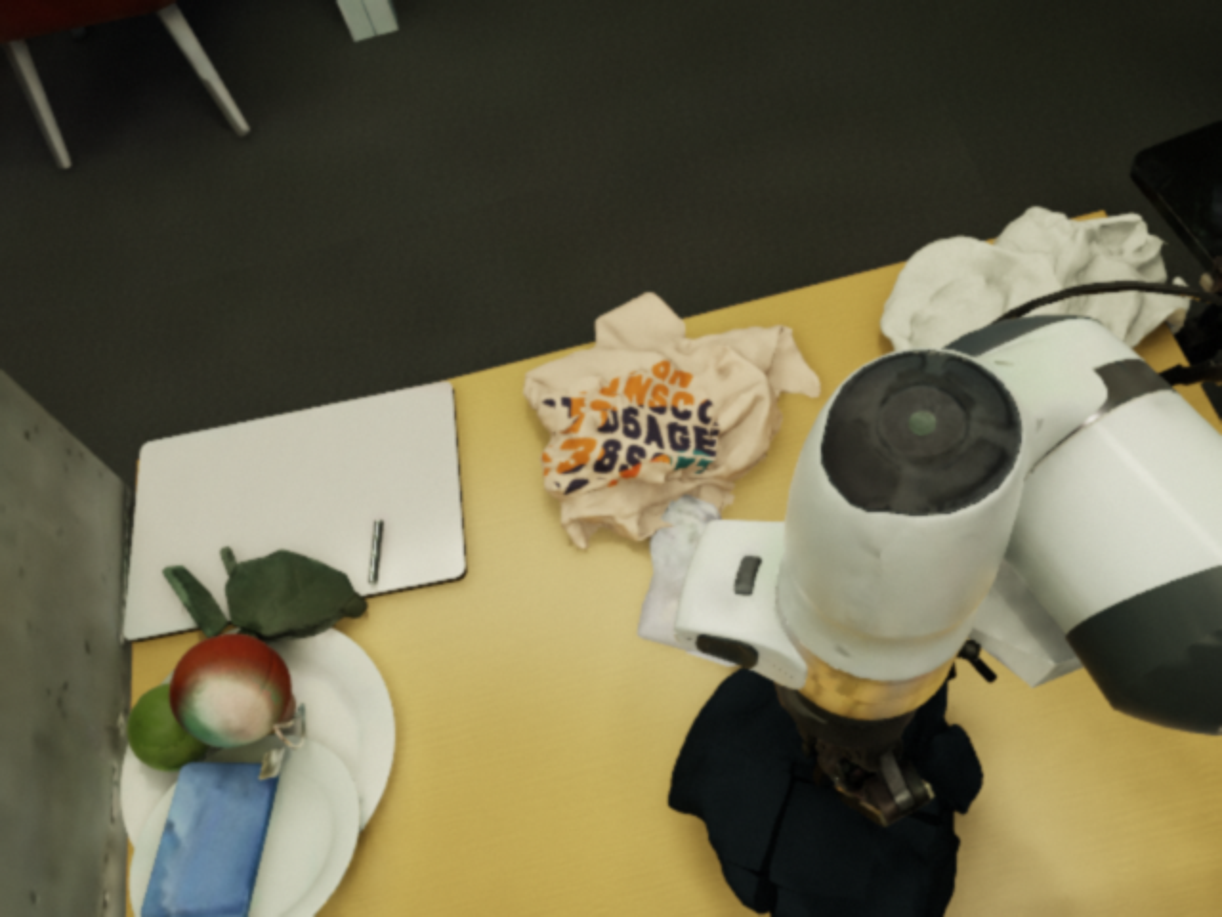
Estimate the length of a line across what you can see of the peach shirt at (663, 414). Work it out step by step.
Real size: about 25.1 cm
Opposite edges: (542, 475), (798, 347)
Size in pixels = sqrt((798 - 542)^2 + (475 - 347)^2) = 286 px
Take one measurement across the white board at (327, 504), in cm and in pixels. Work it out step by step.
Real size: about 29.8 cm
Opposite edges: (132, 542), (459, 479)
Size in pixels = sqrt((459 - 132)^2 + (542 - 479)^2) = 333 px
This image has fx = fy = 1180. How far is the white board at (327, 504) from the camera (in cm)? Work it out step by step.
Distance from the camera = focal length * real size / size in pixels = 1180 * 29.8 / 333 = 105.6 cm
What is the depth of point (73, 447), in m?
0.993
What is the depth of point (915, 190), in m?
2.033
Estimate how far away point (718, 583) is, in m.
0.557
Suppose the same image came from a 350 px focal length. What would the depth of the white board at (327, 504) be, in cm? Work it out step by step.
Distance from the camera = focal length * real size / size in pixels = 350 * 29.8 / 333 = 31.3 cm
